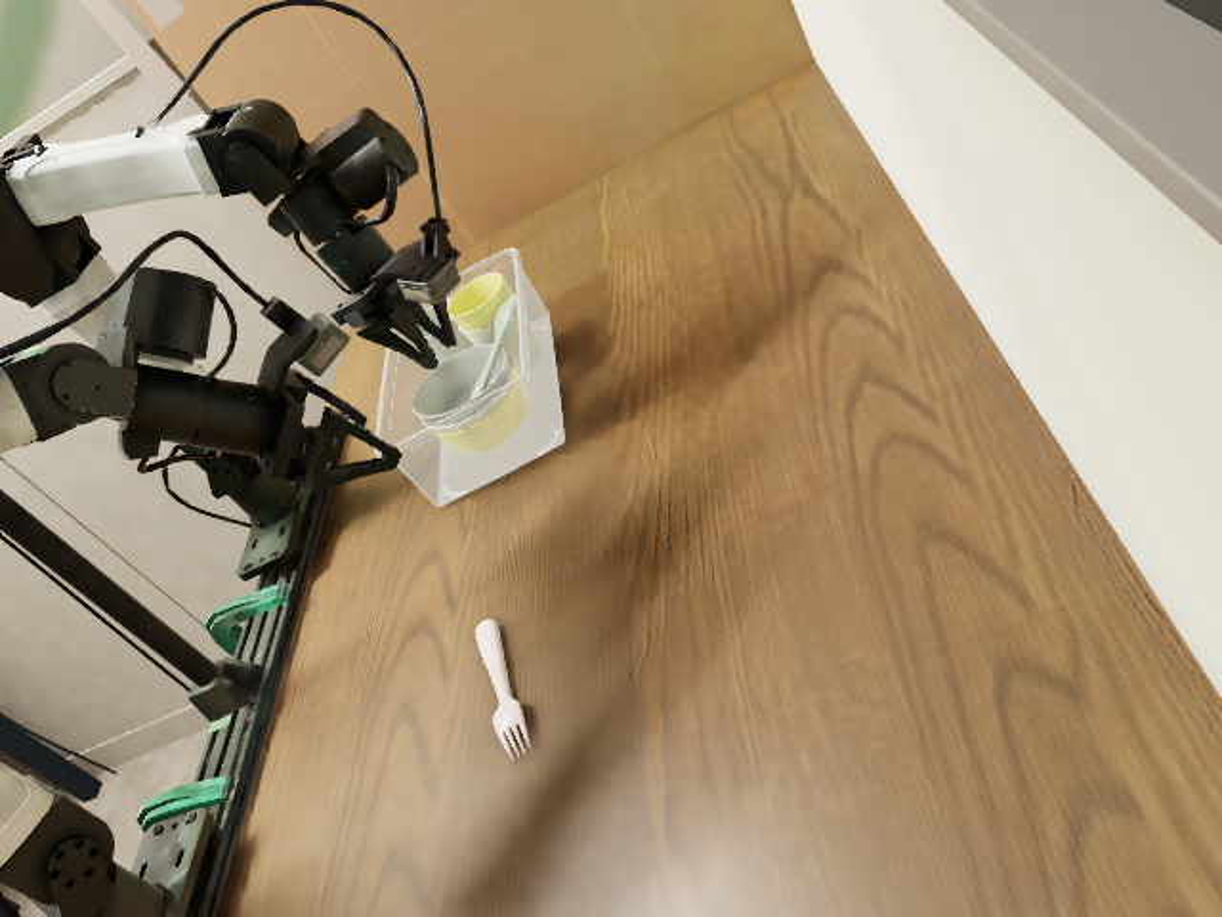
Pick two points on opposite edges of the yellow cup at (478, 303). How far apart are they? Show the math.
Real size ≈ 7.3 cm
Endpoints: (453, 320), (507, 284)
Apparent size = sqrt((507 - 453)^2 + (320 - 284)^2) = 65 px
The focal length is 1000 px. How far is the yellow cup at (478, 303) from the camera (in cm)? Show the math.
Depth = focal length * real size / apparent size = 1000 * 7.3 / 65 = 112.3 cm
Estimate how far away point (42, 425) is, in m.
0.686
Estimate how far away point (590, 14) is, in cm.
137.3
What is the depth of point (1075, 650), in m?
0.614
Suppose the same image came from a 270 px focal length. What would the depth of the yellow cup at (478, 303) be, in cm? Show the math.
Depth = focal length * real size / apparent size = 270 * 7.3 / 65 = 30.3 cm
